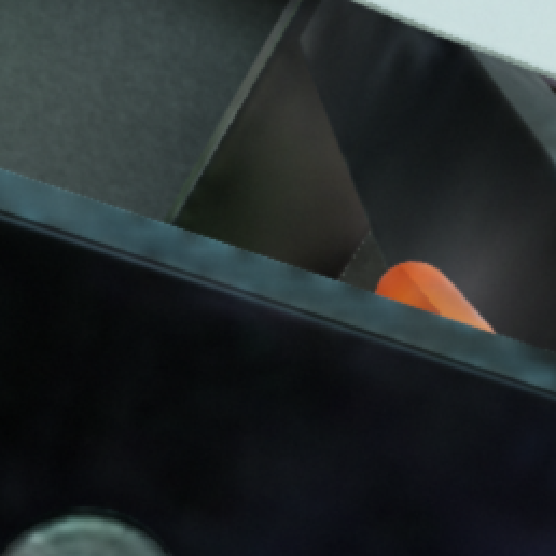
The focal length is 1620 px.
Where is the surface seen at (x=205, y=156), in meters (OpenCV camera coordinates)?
(-0.042, -0.071, 0.946)

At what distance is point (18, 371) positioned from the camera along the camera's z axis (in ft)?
0.543

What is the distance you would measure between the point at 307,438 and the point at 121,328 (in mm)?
23

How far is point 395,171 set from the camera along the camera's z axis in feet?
2.152

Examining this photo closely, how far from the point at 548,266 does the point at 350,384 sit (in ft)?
1.073

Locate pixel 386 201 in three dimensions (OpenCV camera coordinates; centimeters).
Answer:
(4.3, -3.0, 64.9)

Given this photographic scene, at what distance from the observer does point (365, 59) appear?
2.525 feet

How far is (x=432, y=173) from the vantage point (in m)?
0.616

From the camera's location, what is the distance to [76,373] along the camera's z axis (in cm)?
16.6

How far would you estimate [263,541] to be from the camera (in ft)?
0.580

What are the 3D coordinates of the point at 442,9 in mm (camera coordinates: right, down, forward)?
(16, -26, 159)

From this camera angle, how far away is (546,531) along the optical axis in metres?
0.179

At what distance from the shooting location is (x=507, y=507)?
0.582ft

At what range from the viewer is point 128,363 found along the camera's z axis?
166mm

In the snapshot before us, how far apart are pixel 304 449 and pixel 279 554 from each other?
0.045ft
